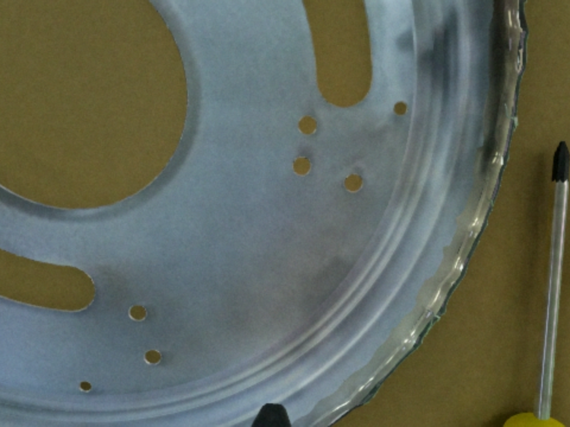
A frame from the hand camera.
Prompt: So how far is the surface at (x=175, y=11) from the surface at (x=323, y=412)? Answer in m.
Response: 0.120m

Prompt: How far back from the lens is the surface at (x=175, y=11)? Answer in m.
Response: 0.129m

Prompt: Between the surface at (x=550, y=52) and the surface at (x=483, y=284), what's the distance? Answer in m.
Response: 0.075m

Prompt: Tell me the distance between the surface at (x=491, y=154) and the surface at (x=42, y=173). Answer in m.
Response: 0.130m

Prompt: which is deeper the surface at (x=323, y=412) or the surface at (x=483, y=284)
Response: The surface at (x=483, y=284)

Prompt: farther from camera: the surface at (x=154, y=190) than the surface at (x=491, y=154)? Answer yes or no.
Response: Yes

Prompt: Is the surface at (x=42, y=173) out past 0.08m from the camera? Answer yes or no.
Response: Yes

